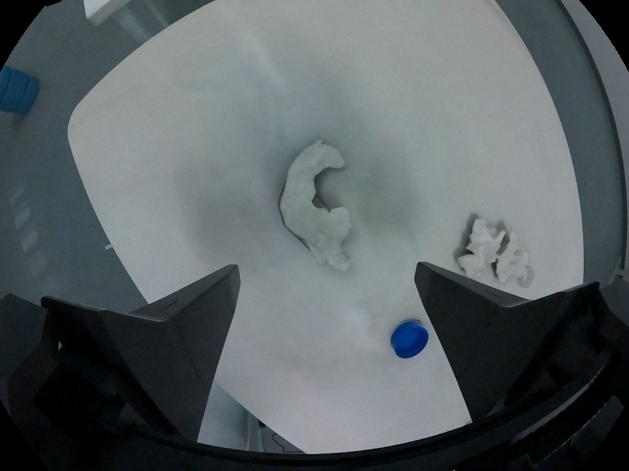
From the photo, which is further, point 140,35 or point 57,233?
point 57,233

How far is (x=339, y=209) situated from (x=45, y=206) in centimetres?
164.8

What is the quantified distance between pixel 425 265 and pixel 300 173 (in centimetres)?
11.1

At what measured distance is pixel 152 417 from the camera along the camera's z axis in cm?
4.1

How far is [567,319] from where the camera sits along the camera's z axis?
3.6 cm

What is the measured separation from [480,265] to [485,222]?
0.05 metres

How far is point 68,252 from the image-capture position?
824mm

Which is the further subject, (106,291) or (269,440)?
(269,440)

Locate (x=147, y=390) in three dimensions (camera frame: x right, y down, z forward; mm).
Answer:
(-39, 36, 39)

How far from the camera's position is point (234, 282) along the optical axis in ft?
0.32

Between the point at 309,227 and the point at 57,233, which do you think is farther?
the point at 57,233

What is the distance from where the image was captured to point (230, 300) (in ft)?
0.30

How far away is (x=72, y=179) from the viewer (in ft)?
2.54

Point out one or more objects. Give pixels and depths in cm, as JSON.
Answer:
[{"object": "crumpled white paper", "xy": [511, 254], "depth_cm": 20.4}, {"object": "blue bottle cap", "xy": [405, 335], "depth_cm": 22.7}]

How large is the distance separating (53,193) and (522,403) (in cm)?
165.0

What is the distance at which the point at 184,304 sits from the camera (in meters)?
0.06

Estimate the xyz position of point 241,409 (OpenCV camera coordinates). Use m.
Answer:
(-0.166, 0.393, 0.437)

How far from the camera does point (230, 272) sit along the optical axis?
92mm
